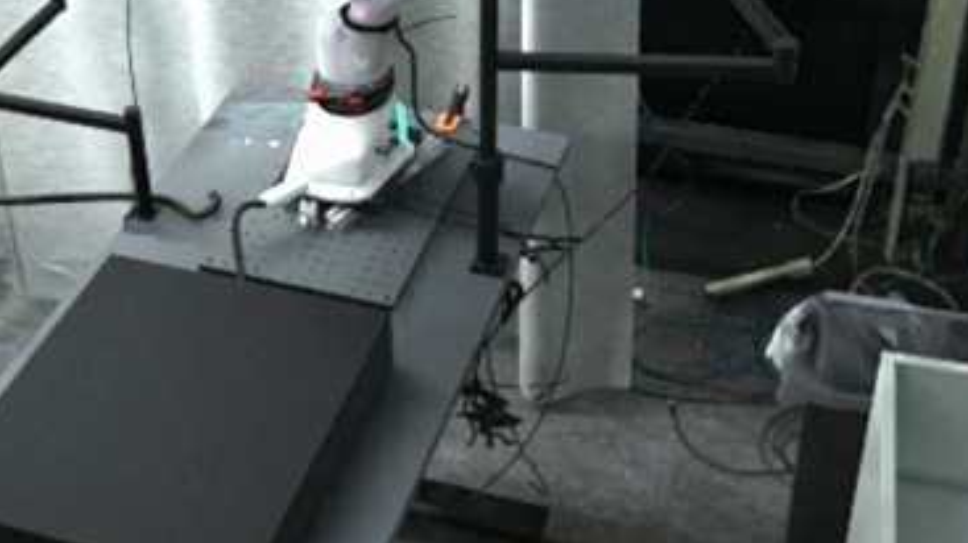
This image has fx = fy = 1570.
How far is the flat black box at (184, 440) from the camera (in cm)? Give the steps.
True size ≈ 43.5 cm
Edges: (2, 390), (333, 482)
Apparent size = √((333 − 2)² + (482 − 390)²) = 344 px
Depth = focal length × true size / apparent size = 1570 × 43.5 / 344 = 198.5 cm
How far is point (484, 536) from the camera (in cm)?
303.9
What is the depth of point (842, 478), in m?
2.739
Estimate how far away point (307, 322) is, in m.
2.082
